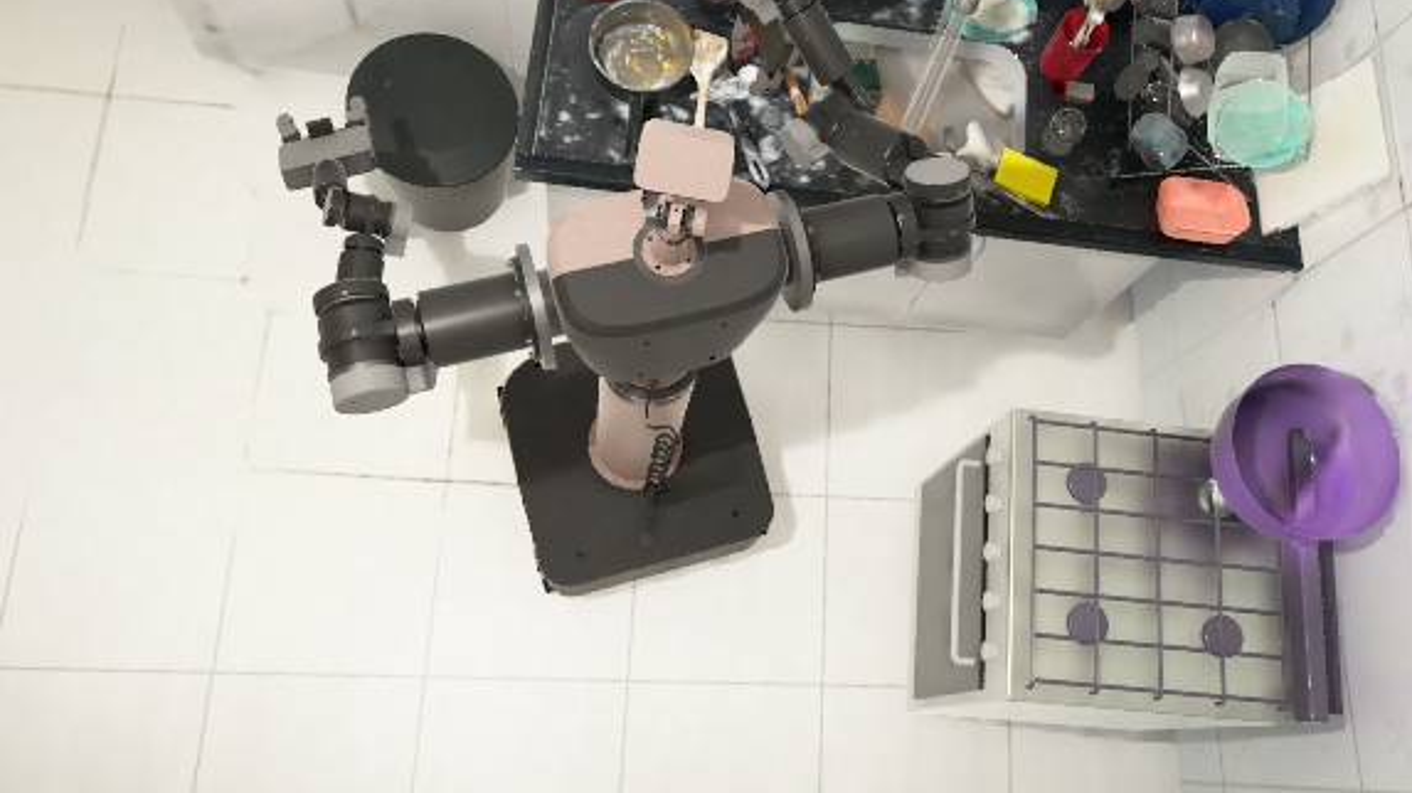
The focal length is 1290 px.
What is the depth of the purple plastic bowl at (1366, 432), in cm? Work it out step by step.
Real size ≈ 30.7 cm
Opposite edges: (1210, 453), (1399, 453)
Apparent size = 1399 - 1210 = 189 px
Depth = focal length * real size / apparent size = 1290 * 30.7 / 189 = 209.5 cm
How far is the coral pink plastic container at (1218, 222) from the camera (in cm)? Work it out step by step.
Real size ≈ 17.9 cm
Opposite edges: (1157, 204), (1249, 217)
Apparent size = sqrt((1249 - 1157)^2 + (217 - 204)^2) = 93 px
Depth = focal length * real size / apparent size = 1290 * 17.9 / 93 = 248.3 cm
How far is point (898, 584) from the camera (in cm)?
288.9
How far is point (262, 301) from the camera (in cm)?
285.9
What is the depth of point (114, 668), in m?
2.595
